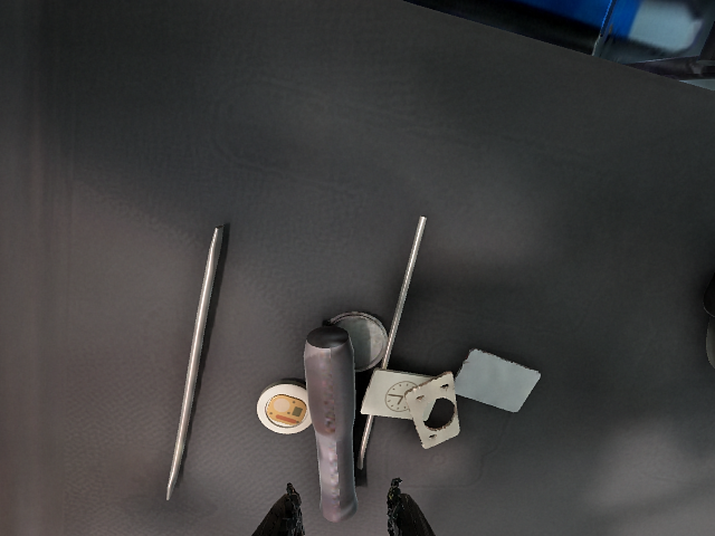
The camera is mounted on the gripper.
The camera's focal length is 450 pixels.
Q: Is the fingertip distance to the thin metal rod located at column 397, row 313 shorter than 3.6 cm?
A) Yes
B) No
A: B
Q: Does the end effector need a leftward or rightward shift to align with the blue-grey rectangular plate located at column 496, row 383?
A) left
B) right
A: B
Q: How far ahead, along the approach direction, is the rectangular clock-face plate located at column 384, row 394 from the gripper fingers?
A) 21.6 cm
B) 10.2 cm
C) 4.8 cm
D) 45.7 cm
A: C
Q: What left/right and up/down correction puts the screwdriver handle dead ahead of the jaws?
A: 0.3 cm to the left; 0.7 cm up.
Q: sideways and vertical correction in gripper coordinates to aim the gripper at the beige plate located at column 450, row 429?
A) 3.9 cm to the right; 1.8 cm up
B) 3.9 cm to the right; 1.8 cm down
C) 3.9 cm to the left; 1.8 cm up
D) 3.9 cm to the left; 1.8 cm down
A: B
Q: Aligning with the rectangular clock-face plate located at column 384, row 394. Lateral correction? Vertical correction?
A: 1.3 cm to the right; 0.1 cm up.
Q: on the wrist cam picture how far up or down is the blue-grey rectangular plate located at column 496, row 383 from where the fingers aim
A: 0.2 cm up.
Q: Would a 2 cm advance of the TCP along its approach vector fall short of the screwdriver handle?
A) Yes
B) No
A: A
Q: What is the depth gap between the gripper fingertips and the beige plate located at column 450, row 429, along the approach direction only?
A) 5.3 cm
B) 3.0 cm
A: A
